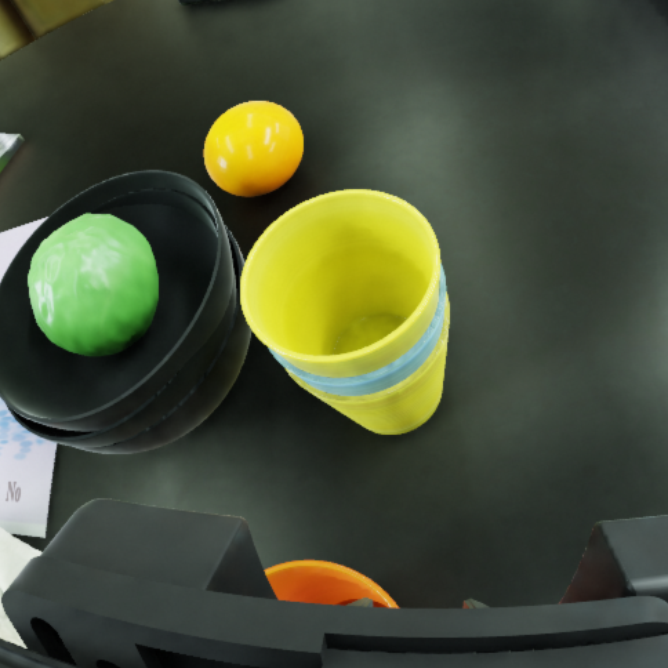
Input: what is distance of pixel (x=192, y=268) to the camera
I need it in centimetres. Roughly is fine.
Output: around 34 centimetres
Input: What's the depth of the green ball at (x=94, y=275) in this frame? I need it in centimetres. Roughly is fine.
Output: around 26 centimetres
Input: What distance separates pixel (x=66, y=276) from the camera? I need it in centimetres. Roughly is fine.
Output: around 26 centimetres
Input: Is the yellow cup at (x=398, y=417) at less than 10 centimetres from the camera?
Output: no
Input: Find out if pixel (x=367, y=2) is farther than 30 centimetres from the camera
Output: yes
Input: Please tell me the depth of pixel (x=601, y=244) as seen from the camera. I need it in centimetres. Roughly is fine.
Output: around 31 centimetres
